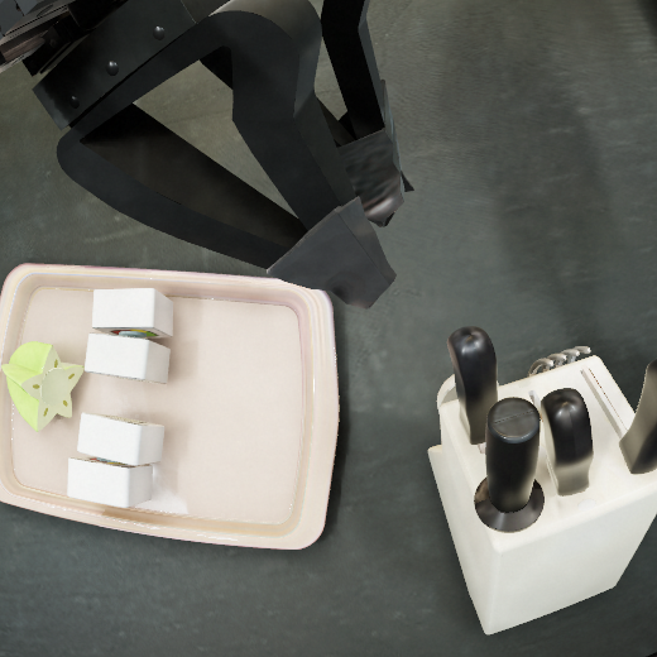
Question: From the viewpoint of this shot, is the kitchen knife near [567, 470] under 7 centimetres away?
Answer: no

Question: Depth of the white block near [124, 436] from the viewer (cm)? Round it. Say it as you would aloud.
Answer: twenty-nine centimetres

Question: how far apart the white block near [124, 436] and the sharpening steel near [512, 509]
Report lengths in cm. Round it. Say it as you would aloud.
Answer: twenty centimetres

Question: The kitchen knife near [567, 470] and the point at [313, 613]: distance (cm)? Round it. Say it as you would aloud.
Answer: twenty centimetres

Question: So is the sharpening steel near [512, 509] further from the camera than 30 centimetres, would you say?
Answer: no

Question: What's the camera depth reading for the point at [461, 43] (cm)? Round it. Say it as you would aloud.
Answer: thirty-six centimetres

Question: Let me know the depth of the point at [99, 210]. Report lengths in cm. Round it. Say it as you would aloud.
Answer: thirty-six centimetres

